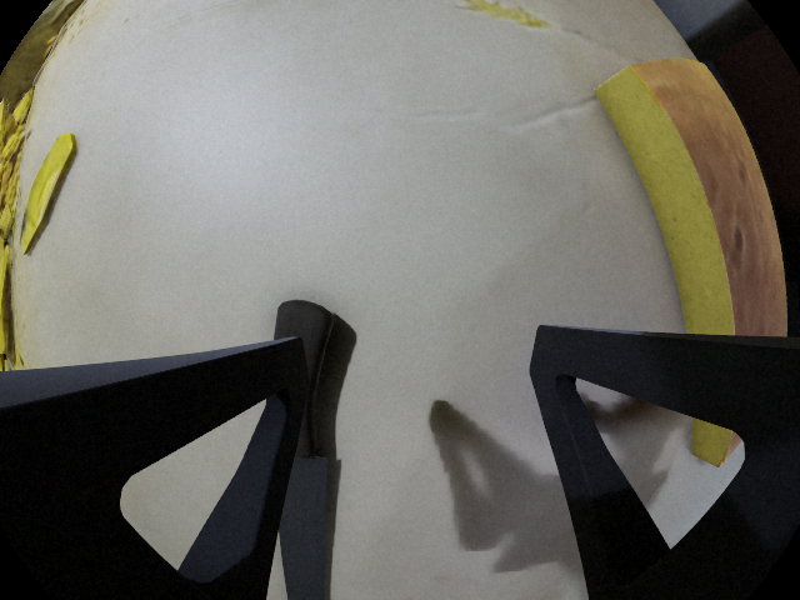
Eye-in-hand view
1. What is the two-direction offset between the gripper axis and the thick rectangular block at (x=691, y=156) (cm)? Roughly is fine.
13 centimetres to the right, 7 centimetres up.
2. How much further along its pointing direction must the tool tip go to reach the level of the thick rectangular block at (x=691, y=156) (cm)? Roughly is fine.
4 centimetres.
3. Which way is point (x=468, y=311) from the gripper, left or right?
Right.
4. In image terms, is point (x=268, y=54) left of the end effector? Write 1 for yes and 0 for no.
1
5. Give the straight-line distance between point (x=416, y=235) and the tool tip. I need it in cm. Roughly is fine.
7 centimetres.
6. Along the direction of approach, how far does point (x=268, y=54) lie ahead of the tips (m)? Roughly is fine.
0.10 metres.
